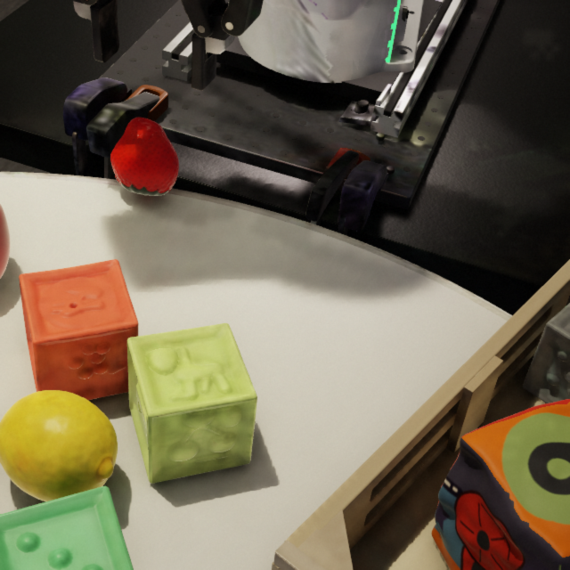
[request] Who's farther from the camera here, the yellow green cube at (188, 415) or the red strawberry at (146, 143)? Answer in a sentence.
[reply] Of the yellow green cube at (188, 415) and the red strawberry at (146, 143), the one with the larger depth is the red strawberry.
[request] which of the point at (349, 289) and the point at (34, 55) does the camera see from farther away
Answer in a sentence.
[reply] Of the point at (349, 289) and the point at (34, 55), the one with the larger depth is the point at (34, 55).
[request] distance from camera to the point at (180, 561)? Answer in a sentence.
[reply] Seen from the camera, the point at (180, 561) lies at a depth of 45.6 cm.
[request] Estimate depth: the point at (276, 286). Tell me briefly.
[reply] The camera depth at the point at (276, 286) is 60.3 cm.
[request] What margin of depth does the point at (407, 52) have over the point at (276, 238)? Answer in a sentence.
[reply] The difference in camera distance, the point at (407, 52) minus the point at (276, 238), is 24.7 cm.
